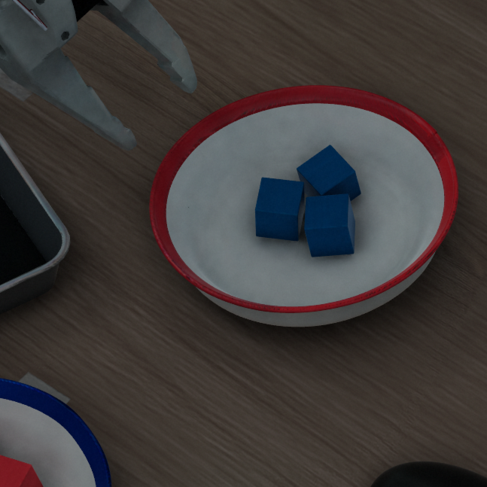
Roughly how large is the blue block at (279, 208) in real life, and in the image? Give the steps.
Physical span ~ 2.8 cm
Opposite edges: (276, 238), (283, 179)
Span in pixels = sqrt((283 - 276)**2 + (238 - 179)**2) = 59 px
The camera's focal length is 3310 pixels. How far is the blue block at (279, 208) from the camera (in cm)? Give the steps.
Distance = focal length * physical span / span in pixels = 3310 * 2.8 / 59 = 157.1 cm
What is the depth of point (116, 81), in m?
1.65
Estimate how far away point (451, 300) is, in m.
1.51
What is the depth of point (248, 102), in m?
1.57
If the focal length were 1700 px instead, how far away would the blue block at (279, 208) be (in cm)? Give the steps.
Distance = focal length * physical span / span in pixels = 1700 * 2.8 / 59 = 80.7 cm
